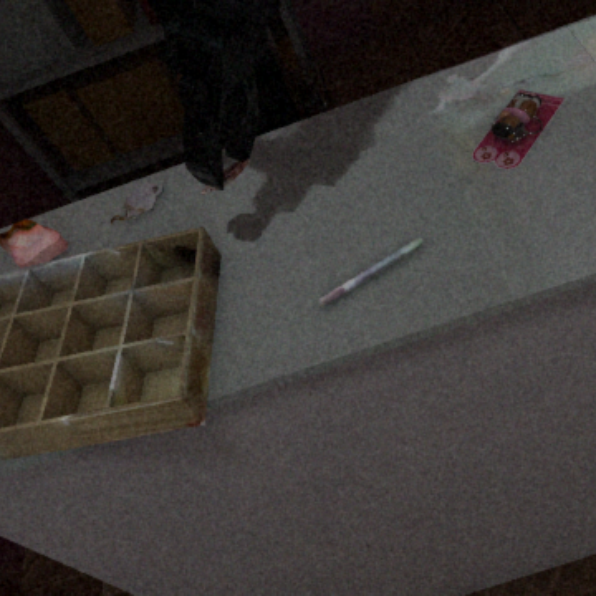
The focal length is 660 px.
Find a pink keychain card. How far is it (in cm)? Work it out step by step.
Pixel: (514, 138)
Edges: (498, 114), (536, 141)
Span in pixels = sqrt((536 - 498)^2 + (141 - 114)^2) = 47 px
Actual span ≈ 5.3 cm
Distance = focal length * actual span / span in pixels = 660 * 5.3 / 47 = 74.4 cm
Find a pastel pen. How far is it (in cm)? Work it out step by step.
Pixel: (368, 273)
Edges: (321, 302), (422, 239)
Span in pixels = sqrt((422 - 321)^2 + (302 - 239)^2) = 119 px
Actual span ≈ 12.4 cm
Distance = focal length * actual span / span in pixels = 660 * 12.4 / 119 = 68.8 cm
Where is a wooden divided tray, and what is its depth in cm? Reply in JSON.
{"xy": [120, 365], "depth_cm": 64.5}
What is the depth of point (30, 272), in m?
0.764
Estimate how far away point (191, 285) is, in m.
0.695
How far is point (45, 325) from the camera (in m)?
0.733
